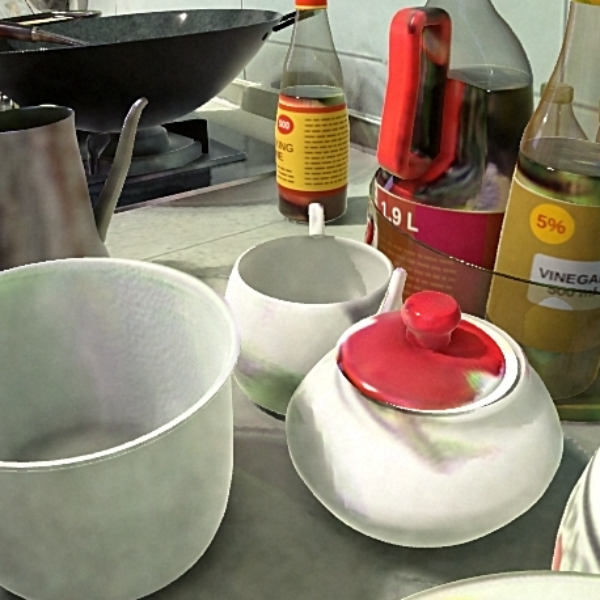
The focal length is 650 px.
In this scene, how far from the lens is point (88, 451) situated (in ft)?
1.105

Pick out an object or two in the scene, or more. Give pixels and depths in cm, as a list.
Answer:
- vinegar bottle [583,148]: 29.3 cm
- steel pitcher [25,224]: 42.7 cm
- red pot lid [473,356]: 27.1 cm

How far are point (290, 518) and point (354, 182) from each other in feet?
1.599

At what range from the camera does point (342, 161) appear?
1.958ft

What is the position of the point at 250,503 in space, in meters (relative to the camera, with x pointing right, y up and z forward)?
(-0.023, -0.102, 0.314)

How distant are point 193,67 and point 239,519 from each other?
474 mm

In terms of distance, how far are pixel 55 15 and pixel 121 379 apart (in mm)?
1055

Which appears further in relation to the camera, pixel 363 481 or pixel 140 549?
pixel 363 481

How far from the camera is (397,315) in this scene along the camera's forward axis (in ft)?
0.992

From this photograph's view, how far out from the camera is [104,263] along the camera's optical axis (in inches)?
12.44

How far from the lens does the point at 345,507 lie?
26.2 cm

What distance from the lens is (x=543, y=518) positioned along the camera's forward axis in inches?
11.88

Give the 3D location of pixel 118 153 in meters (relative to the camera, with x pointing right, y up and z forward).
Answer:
(-0.138, 0.111, 0.472)

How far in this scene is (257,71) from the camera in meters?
1.012

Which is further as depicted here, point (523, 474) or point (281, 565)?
point (281, 565)

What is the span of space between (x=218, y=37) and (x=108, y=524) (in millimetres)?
516

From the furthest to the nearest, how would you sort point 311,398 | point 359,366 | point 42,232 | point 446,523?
point 42,232, point 311,398, point 359,366, point 446,523

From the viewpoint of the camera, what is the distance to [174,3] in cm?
117.1
